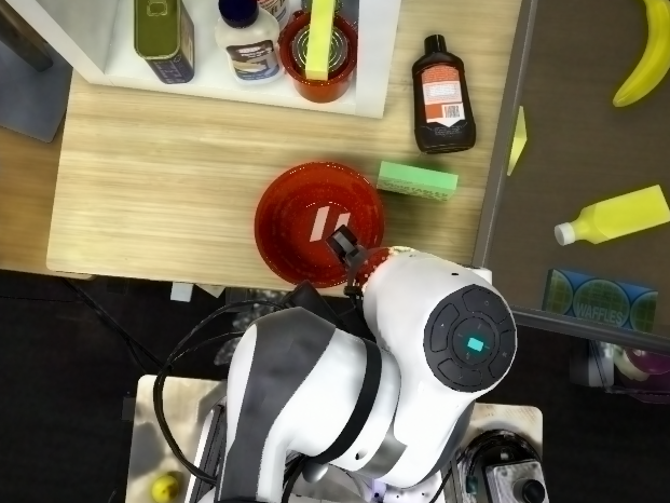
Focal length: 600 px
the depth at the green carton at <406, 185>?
Estimated at 76.1 cm.

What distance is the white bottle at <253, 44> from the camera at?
Looks like 68.0 cm.

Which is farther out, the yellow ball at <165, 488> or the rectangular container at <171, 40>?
The yellow ball lies farther out.

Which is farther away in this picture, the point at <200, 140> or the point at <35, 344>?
The point at <35, 344> is further.

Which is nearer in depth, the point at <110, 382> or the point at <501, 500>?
The point at <501, 500> is closest.

